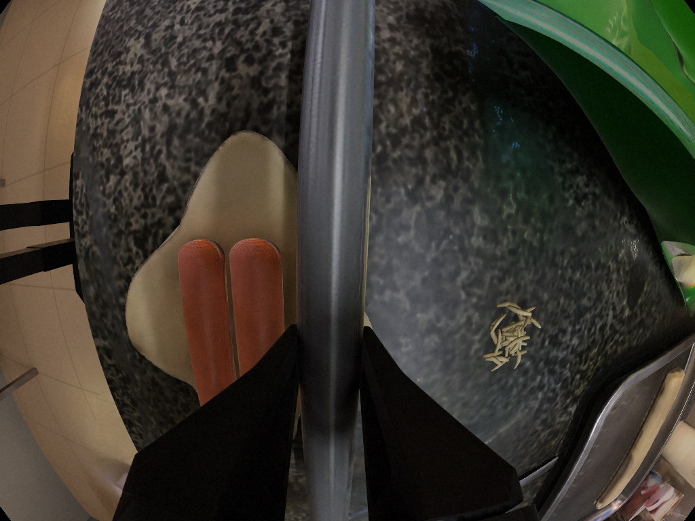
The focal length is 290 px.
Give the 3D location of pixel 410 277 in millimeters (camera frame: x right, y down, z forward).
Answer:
(32, 9, 149)

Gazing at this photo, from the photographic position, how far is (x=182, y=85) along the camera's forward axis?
0.411 ft

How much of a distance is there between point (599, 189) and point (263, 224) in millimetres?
215

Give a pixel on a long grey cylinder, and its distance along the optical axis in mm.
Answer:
(348,174), 81 mm

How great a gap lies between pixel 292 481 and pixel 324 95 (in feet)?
0.789

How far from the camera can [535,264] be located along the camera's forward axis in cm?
15.1

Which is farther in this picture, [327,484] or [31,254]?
[31,254]

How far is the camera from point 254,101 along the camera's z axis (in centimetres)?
13.0

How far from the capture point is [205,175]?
0.133 metres

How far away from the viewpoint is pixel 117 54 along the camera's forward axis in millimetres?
116

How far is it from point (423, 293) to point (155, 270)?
14.9 cm

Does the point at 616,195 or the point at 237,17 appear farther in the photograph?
the point at 616,195

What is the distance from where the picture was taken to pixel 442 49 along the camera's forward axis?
0.416 ft

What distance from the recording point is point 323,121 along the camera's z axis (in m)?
0.077

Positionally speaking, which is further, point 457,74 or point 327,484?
point 457,74

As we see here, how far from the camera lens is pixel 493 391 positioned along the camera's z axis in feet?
0.546

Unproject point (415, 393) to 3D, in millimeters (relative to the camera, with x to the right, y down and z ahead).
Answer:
(16, 31, 63)
